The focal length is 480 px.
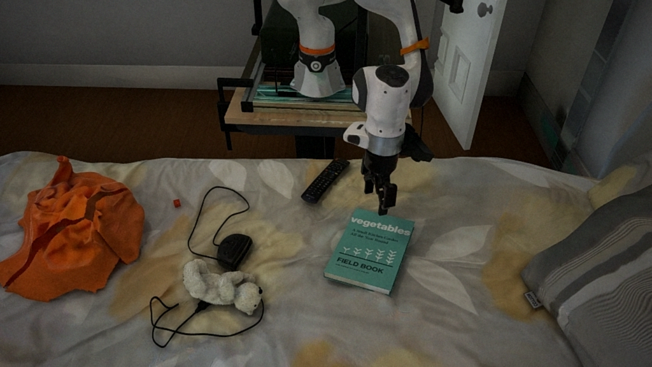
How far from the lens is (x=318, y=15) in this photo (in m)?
1.419

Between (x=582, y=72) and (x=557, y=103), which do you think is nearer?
(x=582, y=72)

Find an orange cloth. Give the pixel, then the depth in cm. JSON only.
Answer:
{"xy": [67, 268], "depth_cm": 103.8}

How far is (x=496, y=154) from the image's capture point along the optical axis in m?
2.612

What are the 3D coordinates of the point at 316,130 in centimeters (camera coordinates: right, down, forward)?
(-3.1, -17.7, 160.6)

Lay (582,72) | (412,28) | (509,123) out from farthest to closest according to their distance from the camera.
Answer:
(509,123) → (582,72) → (412,28)

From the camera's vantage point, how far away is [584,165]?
2239 millimetres

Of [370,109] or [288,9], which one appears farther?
[288,9]

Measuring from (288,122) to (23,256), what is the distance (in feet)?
2.756

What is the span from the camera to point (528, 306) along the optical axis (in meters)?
1.090

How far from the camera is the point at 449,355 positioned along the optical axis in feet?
3.246

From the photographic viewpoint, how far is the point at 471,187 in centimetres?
137.1

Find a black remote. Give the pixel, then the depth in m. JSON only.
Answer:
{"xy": [339, 163], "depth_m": 1.425}

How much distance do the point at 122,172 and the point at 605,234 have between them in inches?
50.17

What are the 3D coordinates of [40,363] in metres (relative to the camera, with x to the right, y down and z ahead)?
(-0.583, 0.367, 0.974)

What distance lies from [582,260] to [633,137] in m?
0.725

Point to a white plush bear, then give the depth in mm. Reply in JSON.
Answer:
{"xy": [195, 271], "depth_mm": 1060}

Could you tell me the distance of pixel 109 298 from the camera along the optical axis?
42.78 inches

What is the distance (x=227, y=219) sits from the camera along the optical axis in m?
1.246

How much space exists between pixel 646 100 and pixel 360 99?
1.405m

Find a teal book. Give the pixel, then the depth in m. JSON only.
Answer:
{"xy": [358, 249], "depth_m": 1.158}
